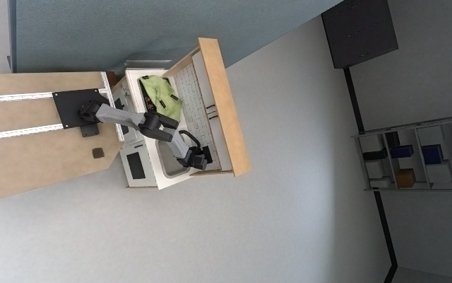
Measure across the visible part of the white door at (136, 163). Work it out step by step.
Actual span ≈ 25.7 cm
Endpoints: (131, 145), (143, 186)
Span in the image = √((143 − 131)² + (186 − 145)²) = 43 px
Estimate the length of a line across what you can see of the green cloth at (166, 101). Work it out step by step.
Actual span ≈ 30.4 cm
Endpoints: (146, 75), (180, 119)
Span in the image = √((180 − 146)² + (119 − 75)²) = 56 px
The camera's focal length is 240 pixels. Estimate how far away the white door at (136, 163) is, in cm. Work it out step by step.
Distance = focal length × actual span ÷ span in the image = 240 × 25.7 ÷ 43 = 143.4 cm
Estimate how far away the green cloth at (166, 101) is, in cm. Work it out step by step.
Distance = focal length × actual span ÷ span in the image = 240 × 30.4 ÷ 56 = 130.3 cm
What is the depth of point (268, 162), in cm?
273.2
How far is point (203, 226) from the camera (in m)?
2.05
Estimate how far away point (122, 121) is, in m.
0.95
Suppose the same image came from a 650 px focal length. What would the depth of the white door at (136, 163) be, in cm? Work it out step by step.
Distance = focal length × actual span ÷ span in the image = 650 × 25.7 ÷ 43 = 388.5 cm
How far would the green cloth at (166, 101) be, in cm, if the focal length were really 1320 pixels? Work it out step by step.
Distance = focal length × actual span ÷ span in the image = 1320 × 30.4 ÷ 56 = 716.6 cm
